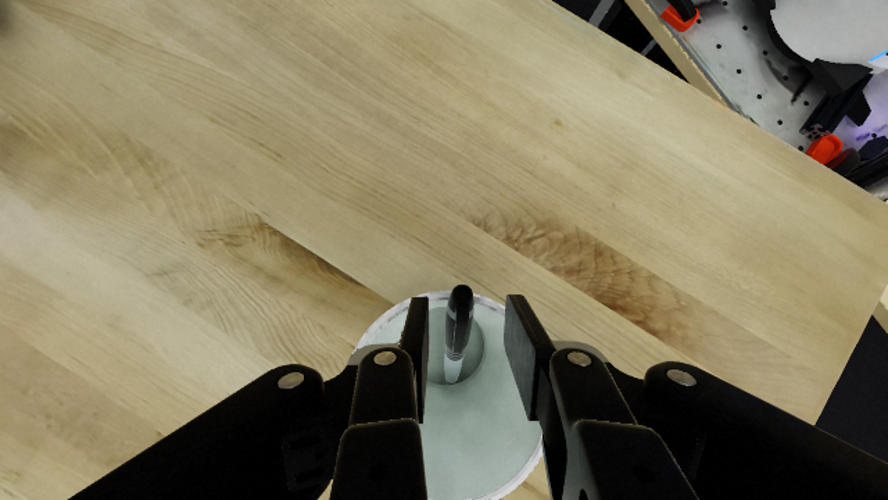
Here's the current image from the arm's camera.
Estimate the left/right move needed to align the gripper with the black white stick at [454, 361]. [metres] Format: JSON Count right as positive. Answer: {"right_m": -0.003}
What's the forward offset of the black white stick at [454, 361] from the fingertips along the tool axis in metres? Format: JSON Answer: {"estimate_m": 0.042}
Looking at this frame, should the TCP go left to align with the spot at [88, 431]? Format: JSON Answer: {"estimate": true}
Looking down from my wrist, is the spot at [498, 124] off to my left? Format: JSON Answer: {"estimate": false}
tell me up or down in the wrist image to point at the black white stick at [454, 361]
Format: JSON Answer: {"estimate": "down"}
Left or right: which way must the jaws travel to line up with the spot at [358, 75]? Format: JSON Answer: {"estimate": "left"}
